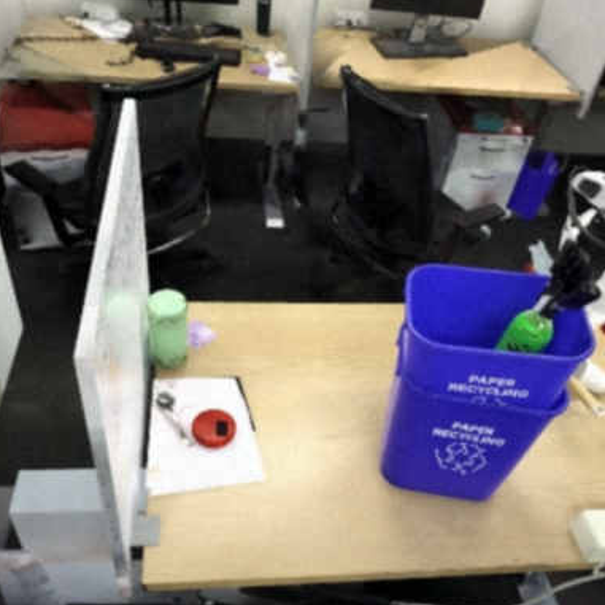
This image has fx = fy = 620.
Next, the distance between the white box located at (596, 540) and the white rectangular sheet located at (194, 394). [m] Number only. 0.833
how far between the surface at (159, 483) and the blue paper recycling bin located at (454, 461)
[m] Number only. 0.558
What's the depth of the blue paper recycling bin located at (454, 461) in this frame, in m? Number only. 1.144
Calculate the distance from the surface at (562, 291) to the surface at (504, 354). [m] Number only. 0.132
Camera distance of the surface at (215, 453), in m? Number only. 1.243
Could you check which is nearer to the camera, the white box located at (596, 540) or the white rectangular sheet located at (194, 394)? white box
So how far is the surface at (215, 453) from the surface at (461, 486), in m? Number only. 0.487
